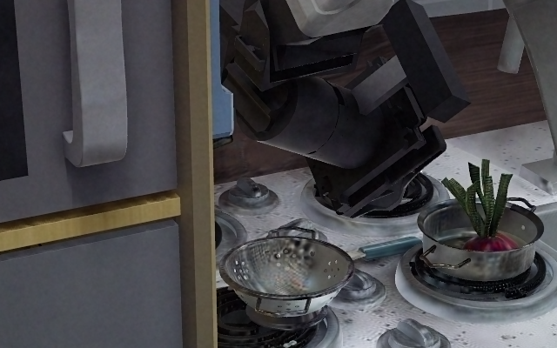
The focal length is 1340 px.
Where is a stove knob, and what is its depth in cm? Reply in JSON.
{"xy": [247, 190], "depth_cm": 120.5}
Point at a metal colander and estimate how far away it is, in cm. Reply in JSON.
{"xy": [278, 285], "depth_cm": 101.2}
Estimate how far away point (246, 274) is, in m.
1.007
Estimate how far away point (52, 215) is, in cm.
78.6
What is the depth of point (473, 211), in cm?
103.0
